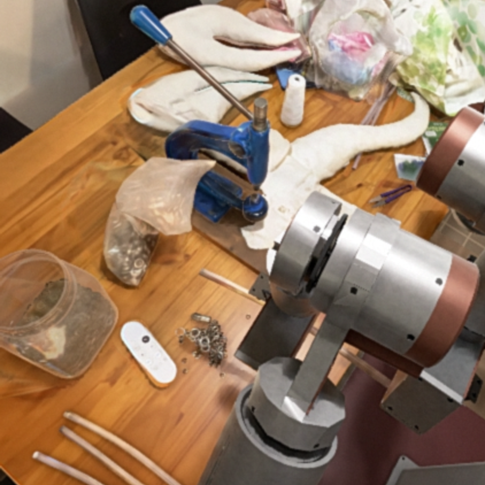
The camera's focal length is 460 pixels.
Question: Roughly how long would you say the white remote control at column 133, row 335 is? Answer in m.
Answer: Estimated 0.122 metres.

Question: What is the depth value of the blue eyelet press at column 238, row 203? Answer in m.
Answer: It's about 0.829 metres away.

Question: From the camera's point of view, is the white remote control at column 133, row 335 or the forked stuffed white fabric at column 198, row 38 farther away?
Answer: That would be the forked stuffed white fabric.

